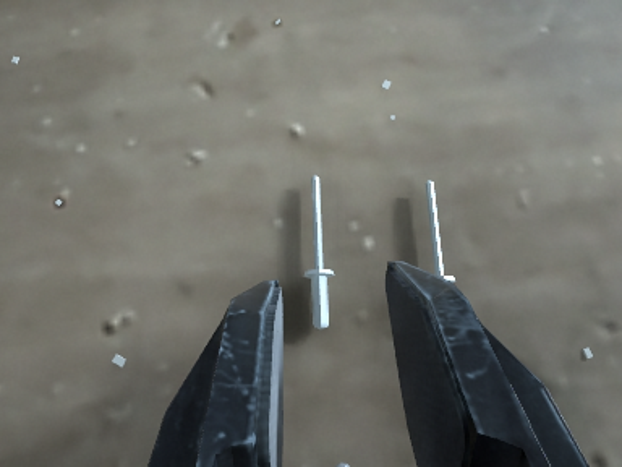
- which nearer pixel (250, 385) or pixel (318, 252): Pixel (250, 385)
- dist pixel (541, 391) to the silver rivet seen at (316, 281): 6 centimeters
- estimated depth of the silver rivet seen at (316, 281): 11 centimeters
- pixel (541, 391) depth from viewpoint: 7 centimeters
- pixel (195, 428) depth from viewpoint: 6 centimeters
